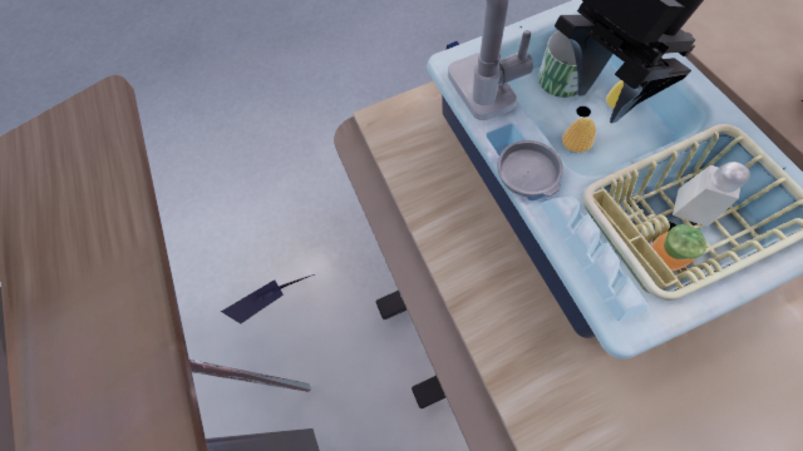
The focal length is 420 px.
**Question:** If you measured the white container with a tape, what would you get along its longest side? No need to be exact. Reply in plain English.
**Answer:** 8 centimetres.

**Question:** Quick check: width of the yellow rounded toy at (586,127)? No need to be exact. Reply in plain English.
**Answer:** Something like 4 centimetres.

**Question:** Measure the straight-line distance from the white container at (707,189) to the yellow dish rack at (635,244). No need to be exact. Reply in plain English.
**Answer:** Roughly 8 centimetres in a straight line.

